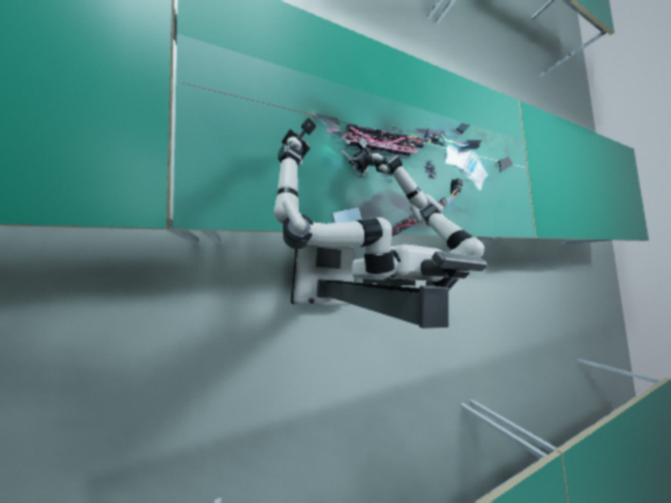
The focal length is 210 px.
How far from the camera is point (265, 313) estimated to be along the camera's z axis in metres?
1.61

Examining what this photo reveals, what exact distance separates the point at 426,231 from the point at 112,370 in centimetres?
206.7

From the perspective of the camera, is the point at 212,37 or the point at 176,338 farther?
the point at 176,338

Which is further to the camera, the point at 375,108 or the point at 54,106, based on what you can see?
the point at 375,108

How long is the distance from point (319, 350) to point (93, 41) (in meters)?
2.00

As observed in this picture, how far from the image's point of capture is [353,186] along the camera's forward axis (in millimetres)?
1125

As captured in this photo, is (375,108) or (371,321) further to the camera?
(371,321)

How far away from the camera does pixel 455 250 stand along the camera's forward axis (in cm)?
75.9

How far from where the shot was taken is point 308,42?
110.6cm

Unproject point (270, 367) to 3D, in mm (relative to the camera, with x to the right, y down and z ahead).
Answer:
(-488, 872, 1593)

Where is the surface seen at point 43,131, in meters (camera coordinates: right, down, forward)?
(-0.969, -0.399, 0.705)

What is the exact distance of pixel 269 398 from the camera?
1.57 metres

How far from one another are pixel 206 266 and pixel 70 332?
2.503ft

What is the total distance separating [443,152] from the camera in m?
1.40

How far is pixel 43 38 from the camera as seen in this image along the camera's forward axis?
28.58 inches

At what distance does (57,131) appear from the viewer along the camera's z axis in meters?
0.72

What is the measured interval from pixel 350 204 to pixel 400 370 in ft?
5.65
